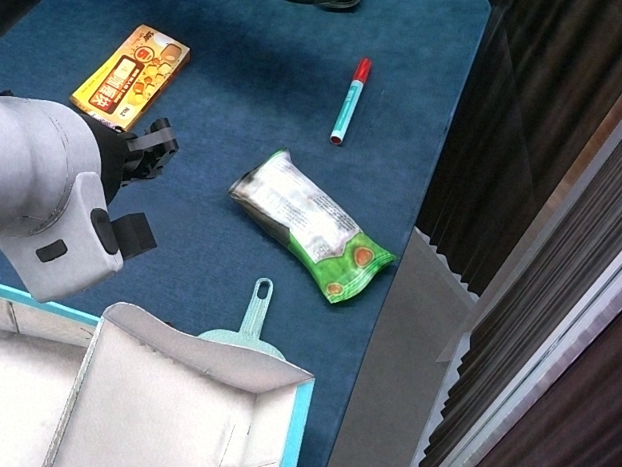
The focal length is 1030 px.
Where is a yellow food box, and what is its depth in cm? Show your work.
Position in the image: (142, 62)
Edges: (110, 57), (156, 97)
Apparent size = √((156 - 110)² + (97 - 57)²) = 61 px
True size ≈ 7.8 cm
Distance = focal length × true size / apparent size = 1030 × 7.8 / 61 = 131.7 cm
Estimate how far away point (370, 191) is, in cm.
124.7
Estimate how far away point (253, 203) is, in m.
1.181
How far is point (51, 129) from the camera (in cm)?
62.3
